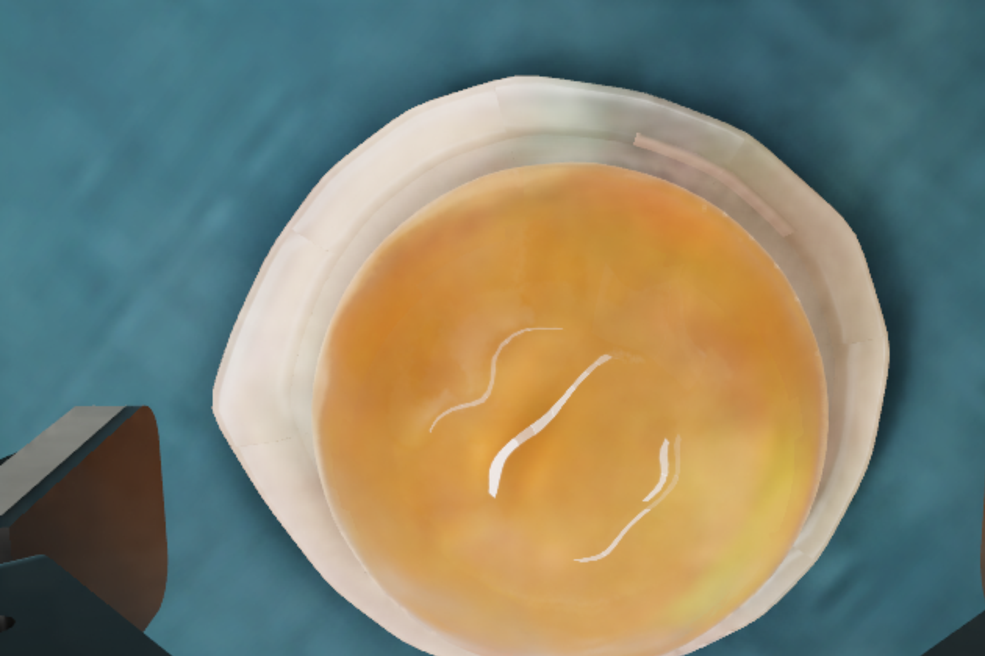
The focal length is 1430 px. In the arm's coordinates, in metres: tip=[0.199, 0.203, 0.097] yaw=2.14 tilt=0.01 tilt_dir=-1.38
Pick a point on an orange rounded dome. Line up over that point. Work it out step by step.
Orange rounded dome: at (616, 483)
Where the gripper would land: (577, 423)
Gap right in the picture ~ 0.005 m
Gap up in the picture ~ -0.008 m
Picture right, in the arm's axes = (cos(yaw), sin(yaw)) = (cos(2.14), sin(2.14)) = (-0.539, 0.842)
Picture up, in the arm's axes = (-sin(yaw), cos(yaw)) = (-0.842, -0.539)
Move = gap right * picture right + gap up * picture up = 0.005 * (-0.539, 0.842) + (-0.008) * (-0.842, -0.539) = (0.004, 0.009) m
Target = tip + move = (0.199, 0.203) + (0.004, 0.009) = (0.203, 0.212) m
Length of the move = sqrt(0.004**2 + 0.009**2) = 0.010 m
Lined up already (within 0.02 m)? 0.010 < 0.02, so yes
